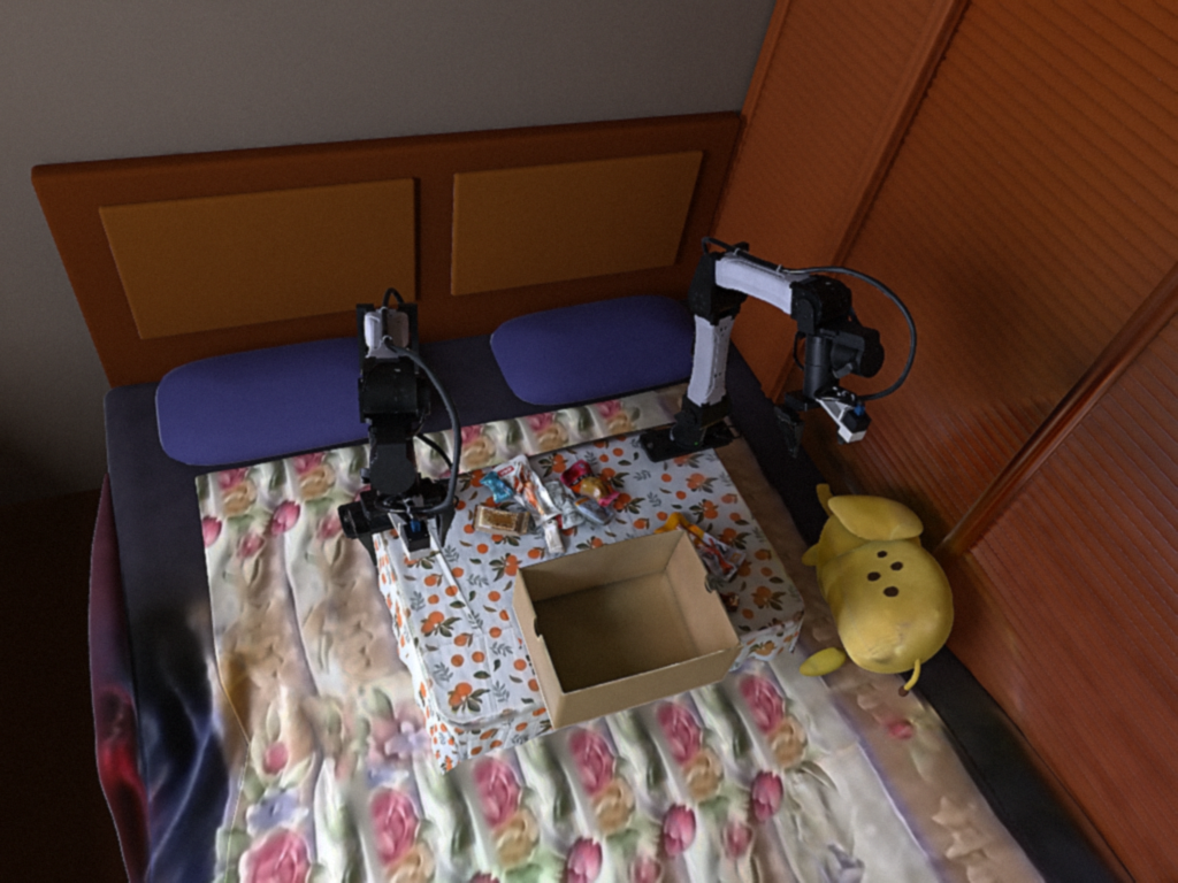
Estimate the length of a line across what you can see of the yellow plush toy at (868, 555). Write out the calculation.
Real span ≈ 38.1 cm
Opposite edges: (838, 495), (922, 663)
Span in pixels = √((922 - 838)² + (663 - 495)²) = 188 px
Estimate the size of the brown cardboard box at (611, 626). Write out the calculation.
Real span ≈ 33.4 cm
Opposite edges: (528, 652), (718, 595)
Span in pixels = √((718 - 528)² + (652 - 595)²) = 198 px
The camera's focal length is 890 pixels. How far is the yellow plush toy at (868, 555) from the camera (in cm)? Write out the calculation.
Distance from the camera = focal length × real span / span in pixels = 890 × 38.1 / 188 = 180.4 cm
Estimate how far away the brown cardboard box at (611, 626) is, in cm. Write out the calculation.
Distance from the camera = focal length × real span / span in pixels = 890 × 33.4 / 198 = 150.1 cm
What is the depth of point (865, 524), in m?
1.851
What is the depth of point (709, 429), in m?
1.878
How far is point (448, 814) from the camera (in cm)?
159.4
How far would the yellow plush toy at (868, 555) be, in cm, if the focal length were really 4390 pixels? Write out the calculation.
Distance from the camera = focal length × real span / span in pixels = 4390 × 38.1 / 188 = 889.7 cm
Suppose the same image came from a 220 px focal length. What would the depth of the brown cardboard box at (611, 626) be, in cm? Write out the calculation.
Distance from the camera = focal length × real span / span in pixels = 220 × 33.4 / 198 = 37.1 cm
